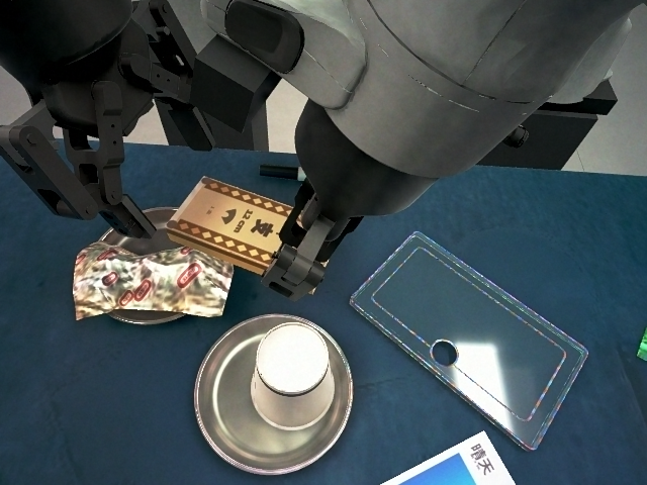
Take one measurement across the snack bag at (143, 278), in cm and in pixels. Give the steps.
Physical size ≈ 14.5 cm
Opposite edges: (74, 280), (232, 277)
Size in the image = sqrt((232 - 74)^2 + (280 - 277)^2) = 158 px
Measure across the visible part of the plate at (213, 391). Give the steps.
Physical size ≈ 13.5 cm
Opposite edges: (273, 314), (273, 474)
Size in the image = 474 - 314 = 160 px
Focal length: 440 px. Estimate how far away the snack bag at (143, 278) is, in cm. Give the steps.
Depth = focal length * physical size / size in the image = 440 * 14.5 / 158 = 40.4 cm
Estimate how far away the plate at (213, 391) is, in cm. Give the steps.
Depth = focal length * physical size / size in the image = 440 * 13.5 / 160 = 37.1 cm
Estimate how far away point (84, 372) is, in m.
0.40
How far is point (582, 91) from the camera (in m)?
0.61
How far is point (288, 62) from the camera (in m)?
0.16
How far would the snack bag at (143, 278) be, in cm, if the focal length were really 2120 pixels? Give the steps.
Depth = focal length * physical size / size in the image = 2120 * 14.5 / 158 = 194.6 cm
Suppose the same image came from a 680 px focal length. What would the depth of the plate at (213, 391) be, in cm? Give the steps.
Depth = focal length * physical size / size in the image = 680 * 13.5 / 160 = 57.4 cm
